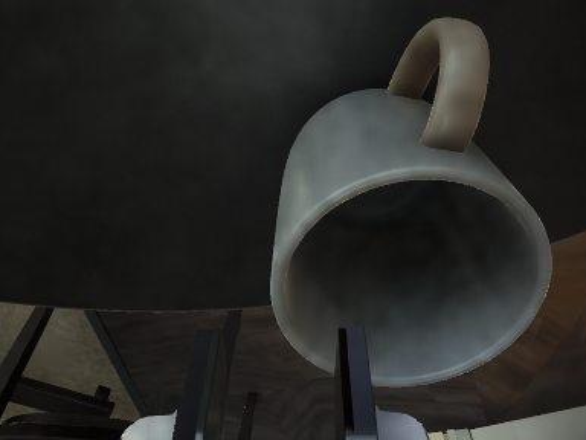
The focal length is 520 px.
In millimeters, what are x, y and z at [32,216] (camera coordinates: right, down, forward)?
(-137, -2, 273)

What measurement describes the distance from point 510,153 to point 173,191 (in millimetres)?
171

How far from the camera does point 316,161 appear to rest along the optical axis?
0.176m

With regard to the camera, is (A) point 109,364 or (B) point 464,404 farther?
(B) point 464,404

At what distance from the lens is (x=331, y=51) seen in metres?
0.232

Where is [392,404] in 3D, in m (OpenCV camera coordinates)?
(0.283, 0.520, 1.472)

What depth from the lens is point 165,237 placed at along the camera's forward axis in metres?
0.281

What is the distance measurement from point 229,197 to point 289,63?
0.075 meters

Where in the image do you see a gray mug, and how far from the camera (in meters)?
(463, 257), 0.218 meters

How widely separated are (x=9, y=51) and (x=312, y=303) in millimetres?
173

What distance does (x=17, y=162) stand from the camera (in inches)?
10.12

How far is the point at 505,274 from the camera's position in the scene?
18.9 cm

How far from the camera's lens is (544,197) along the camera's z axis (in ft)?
0.891

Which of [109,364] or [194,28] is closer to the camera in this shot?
[194,28]

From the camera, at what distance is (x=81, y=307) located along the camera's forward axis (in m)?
0.305

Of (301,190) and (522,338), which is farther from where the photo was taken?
(522,338)

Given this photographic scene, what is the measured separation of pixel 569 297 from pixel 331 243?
1.237 meters

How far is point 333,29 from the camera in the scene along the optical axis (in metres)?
0.227
